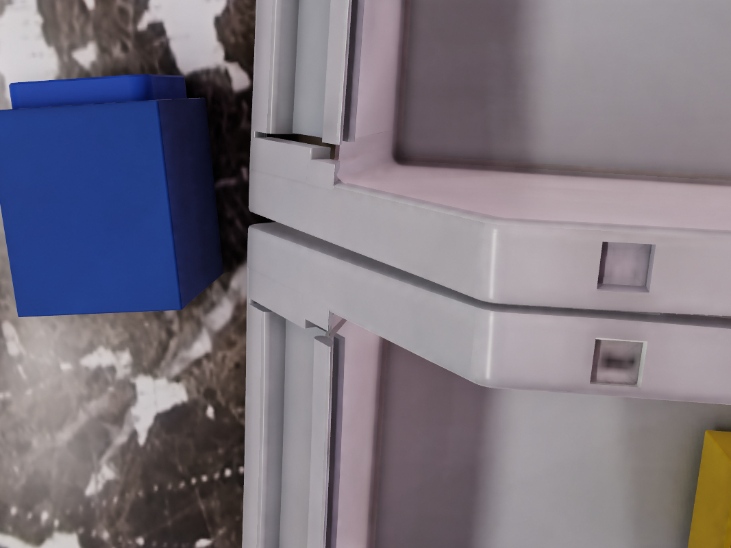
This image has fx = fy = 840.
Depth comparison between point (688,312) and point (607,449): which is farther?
point (607,449)

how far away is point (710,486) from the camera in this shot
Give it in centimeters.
17.4 centimetres

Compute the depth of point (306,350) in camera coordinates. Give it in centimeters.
15.0 centimetres

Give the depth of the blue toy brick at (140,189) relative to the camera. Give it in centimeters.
15.3 centimetres

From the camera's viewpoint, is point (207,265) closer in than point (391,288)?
no

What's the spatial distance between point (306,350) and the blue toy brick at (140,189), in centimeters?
4.2 centimetres

